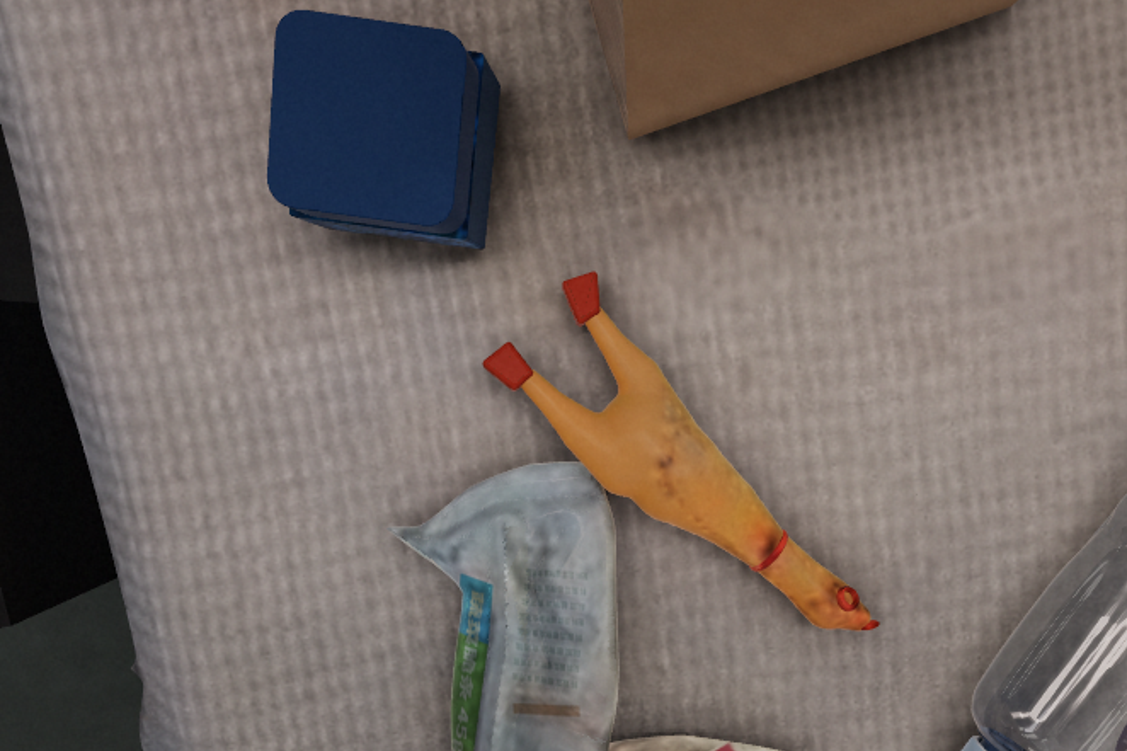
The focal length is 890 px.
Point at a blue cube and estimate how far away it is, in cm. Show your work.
Pixel: (389, 104)
Edges: (270, 113), (495, 143)
Size in the image = sqrt((495 - 270)^2 + (143 - 113)^2) = 227 px
Actual size ≈ 8.1 cm
Distance from the camera = focal length * actual size / size in the image = 890 * 8.1 / 227 = 31.8 cm
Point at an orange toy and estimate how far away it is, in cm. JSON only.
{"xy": [651, 452], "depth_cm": 33.5}
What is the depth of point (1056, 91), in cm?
34.9
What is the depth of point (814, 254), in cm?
35.8
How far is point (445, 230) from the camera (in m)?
0.313
